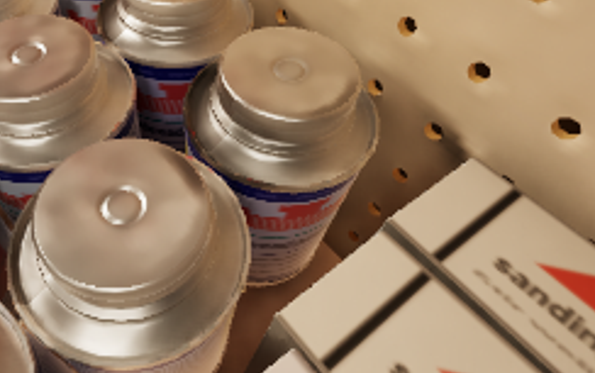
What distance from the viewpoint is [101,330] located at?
94 mm

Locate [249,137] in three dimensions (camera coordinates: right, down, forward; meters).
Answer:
(-0.017, -0.015, 0.130)

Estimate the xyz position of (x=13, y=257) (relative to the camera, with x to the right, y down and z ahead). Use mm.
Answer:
(-77, 19, 97)

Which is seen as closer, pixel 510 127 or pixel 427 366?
pixel 427 366

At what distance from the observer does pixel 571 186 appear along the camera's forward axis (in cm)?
13.9

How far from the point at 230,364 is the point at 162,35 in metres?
0.134

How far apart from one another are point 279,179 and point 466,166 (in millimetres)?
53

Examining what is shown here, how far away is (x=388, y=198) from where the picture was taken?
0.190m

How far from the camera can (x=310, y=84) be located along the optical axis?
131 mm

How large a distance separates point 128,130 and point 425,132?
10.4 cm

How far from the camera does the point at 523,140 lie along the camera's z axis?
5.56 inches

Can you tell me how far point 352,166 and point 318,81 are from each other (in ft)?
0.096

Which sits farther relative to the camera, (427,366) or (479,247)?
(479,247)

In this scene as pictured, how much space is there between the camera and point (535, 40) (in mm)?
126

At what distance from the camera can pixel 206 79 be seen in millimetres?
152

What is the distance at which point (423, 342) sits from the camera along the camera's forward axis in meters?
0.105
